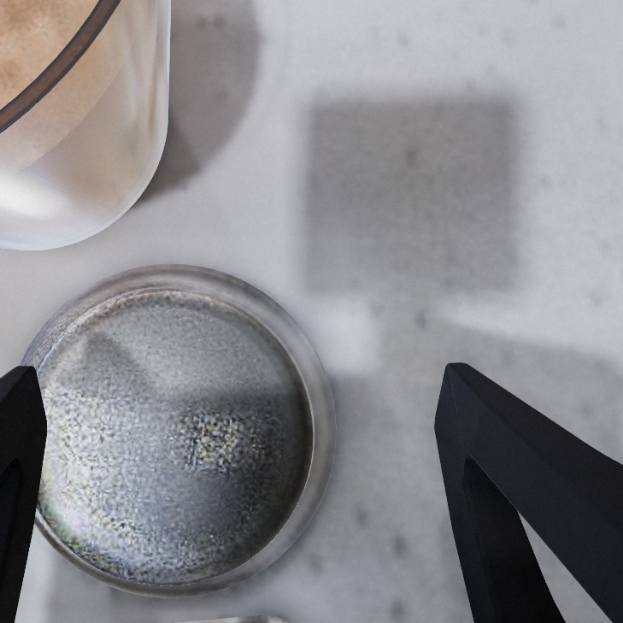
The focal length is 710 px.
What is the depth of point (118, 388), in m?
0.141
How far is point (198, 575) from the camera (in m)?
0.139
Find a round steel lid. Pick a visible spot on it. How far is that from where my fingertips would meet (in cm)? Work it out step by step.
Where the fingertips would meet: at (238, 393), depth ≈ 11.6 cm
Round steel lid: at (175, 422), depth ≈ 14.0 cm
Forward = object depth - fingertip depth = 14.0 - 11.6 = 2.4 cm
Right of the fingertips ≈ -1.1 cm
Down from the fingertips ≈ 0.9 cm
Total distance = √(forward² + right² + down²) = √(2.4² + (-1.1)² + 0.9²) = 2.8 cm
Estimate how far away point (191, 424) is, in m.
0.140
